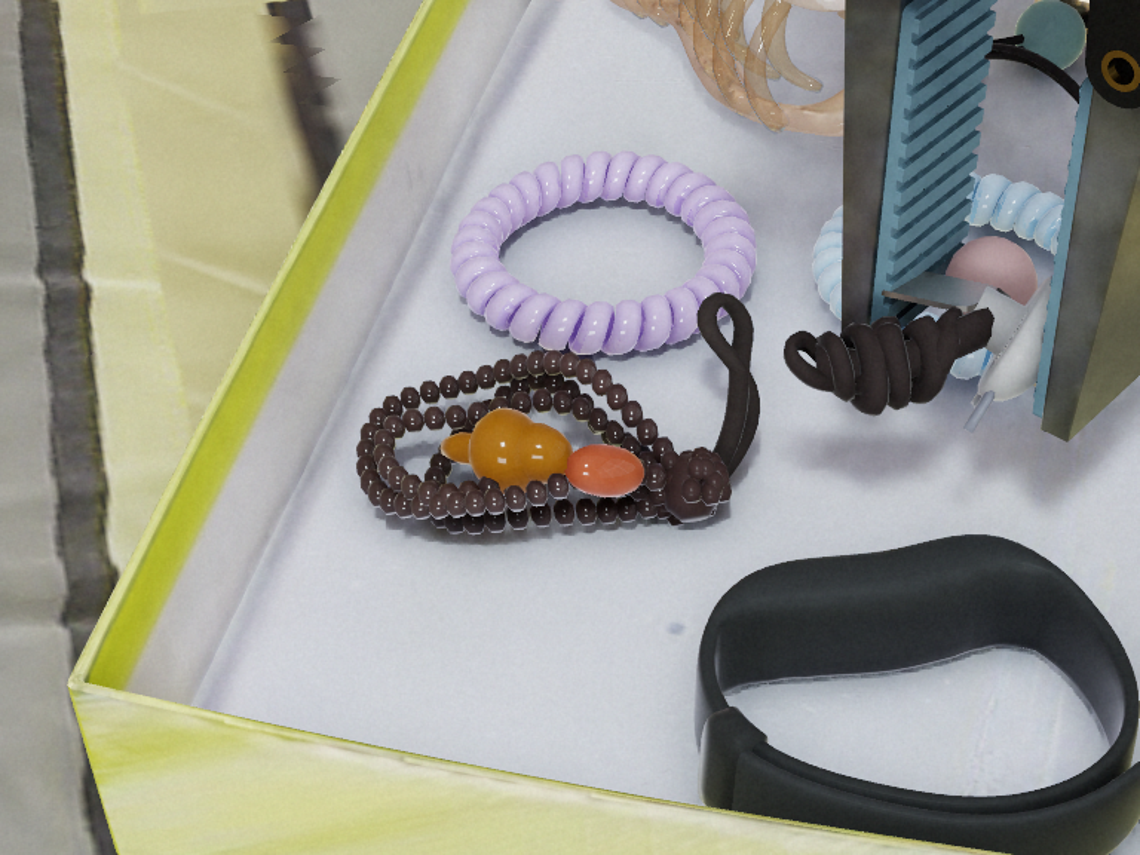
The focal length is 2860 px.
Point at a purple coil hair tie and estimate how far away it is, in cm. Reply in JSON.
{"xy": [639, 330], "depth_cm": 48.9}
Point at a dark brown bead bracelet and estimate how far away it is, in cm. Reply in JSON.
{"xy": [538, 459], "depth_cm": 44.1}
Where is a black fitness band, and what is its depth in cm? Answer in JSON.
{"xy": [974, 604], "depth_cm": 42.7}
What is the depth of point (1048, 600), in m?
0.43
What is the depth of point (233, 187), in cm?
53.8
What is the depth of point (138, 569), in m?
0.40
